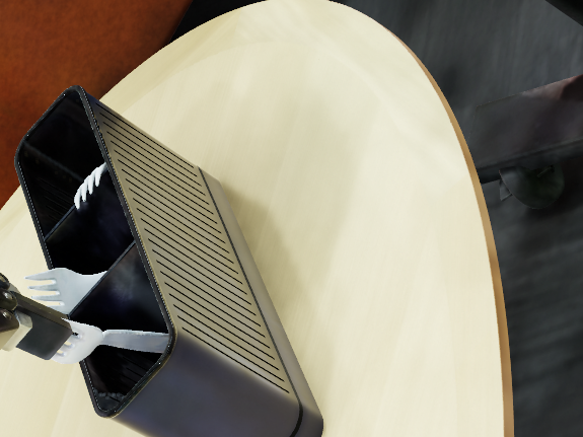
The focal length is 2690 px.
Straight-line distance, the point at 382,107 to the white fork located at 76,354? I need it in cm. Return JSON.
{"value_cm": 25}

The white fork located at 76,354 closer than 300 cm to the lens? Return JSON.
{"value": true}

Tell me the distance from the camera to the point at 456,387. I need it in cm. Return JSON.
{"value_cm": 134}

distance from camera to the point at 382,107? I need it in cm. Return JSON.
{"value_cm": 150}

